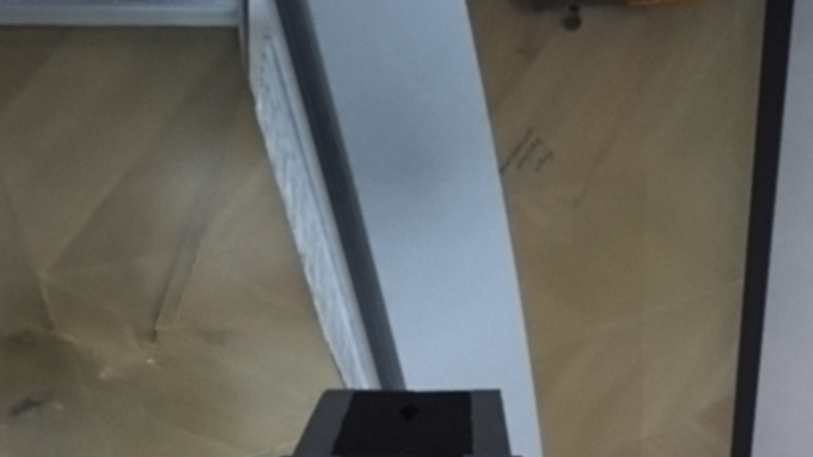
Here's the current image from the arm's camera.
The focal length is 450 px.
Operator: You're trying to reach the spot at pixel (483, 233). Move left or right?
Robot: right
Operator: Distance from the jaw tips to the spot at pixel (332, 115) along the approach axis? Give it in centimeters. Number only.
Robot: 14.2
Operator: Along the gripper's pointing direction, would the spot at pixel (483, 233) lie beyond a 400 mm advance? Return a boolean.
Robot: False
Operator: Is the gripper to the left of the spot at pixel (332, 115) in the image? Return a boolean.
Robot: False
